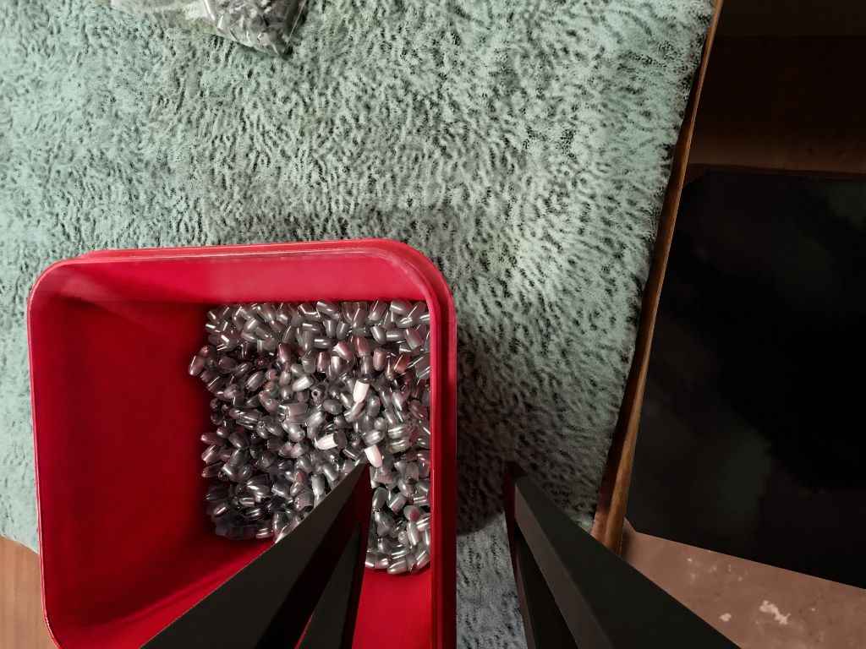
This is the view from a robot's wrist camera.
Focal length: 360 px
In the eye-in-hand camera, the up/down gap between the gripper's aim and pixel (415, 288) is 0.05m up.
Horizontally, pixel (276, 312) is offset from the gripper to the left.
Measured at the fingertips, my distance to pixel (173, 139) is 0.17m.
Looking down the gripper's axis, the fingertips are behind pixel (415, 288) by 0.03m.
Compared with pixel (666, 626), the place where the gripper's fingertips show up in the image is higher.
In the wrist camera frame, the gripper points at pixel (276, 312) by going up.
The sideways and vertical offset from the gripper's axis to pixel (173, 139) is 0.11m left and 0.10m up.
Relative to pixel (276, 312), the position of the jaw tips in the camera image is lower.
